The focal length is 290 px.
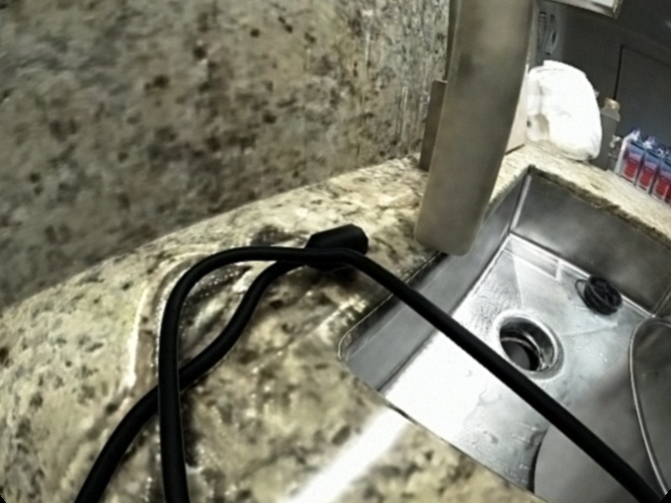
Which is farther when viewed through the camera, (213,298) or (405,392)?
(405,392)

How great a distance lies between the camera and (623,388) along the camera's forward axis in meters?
0.107

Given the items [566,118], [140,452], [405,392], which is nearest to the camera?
[140,452]

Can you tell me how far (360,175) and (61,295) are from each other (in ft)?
0.865

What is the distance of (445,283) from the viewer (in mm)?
229

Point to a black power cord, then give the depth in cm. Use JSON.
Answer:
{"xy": [350, 249], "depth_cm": 13.5}

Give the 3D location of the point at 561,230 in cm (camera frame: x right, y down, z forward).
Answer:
(42.8, -3.6, 42.5)

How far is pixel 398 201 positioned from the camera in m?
0.229

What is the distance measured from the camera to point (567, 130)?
521 millimetres

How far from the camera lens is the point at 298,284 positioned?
14.2cm

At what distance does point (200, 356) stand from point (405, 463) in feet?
0.265

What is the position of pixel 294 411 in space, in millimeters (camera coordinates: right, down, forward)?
(-14, 55, 88)

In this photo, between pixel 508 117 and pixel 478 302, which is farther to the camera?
pixel 478 302

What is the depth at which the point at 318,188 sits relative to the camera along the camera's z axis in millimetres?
240

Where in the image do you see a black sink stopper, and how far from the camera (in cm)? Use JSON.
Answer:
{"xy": [605, 292], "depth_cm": 33.2}

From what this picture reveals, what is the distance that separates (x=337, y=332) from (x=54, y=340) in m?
0.142

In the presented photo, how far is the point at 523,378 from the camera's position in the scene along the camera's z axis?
3.09 inches

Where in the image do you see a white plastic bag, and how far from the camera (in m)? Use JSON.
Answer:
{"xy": [573, 133], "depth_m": 0.516}

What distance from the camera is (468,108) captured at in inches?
4.71

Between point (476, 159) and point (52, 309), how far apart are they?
246 mm
